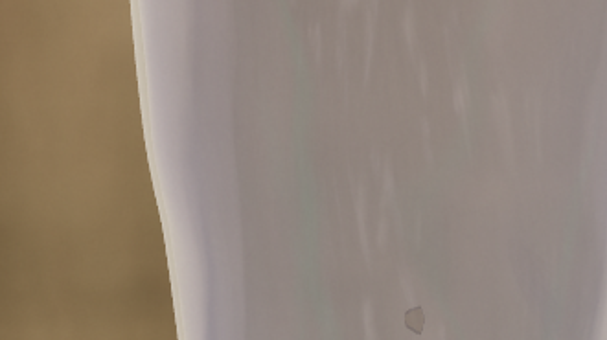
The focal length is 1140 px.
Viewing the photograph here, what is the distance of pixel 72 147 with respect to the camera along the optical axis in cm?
16.6

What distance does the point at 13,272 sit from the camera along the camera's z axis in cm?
17.8

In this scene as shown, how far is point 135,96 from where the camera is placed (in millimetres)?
162

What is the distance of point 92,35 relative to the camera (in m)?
0.157

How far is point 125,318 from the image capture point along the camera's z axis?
182 mm

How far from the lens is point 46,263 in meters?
0.177
